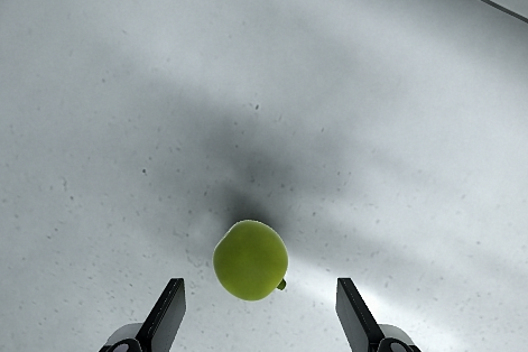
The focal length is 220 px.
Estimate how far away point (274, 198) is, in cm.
20.9
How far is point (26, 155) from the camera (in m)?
0.211
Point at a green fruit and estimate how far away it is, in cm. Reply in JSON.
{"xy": [251, 257], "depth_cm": 15.9}
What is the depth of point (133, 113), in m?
0.209
